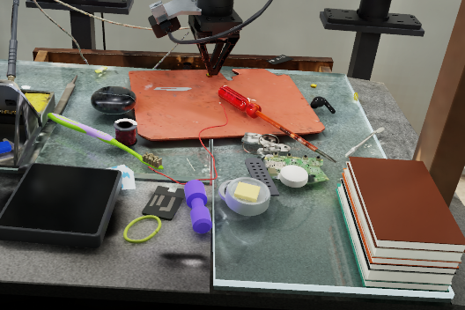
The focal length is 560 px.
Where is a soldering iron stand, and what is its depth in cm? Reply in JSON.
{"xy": [9, 119], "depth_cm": 73.2}
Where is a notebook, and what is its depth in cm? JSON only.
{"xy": [368, 274], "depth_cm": 54.9}
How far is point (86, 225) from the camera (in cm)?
59.2
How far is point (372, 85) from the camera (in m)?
1.004
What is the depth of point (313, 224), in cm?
64.6
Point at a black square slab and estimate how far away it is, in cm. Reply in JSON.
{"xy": [92, 191], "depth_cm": 64.2}
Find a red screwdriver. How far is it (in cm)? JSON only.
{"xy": [239, 98], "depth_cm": 82.7}
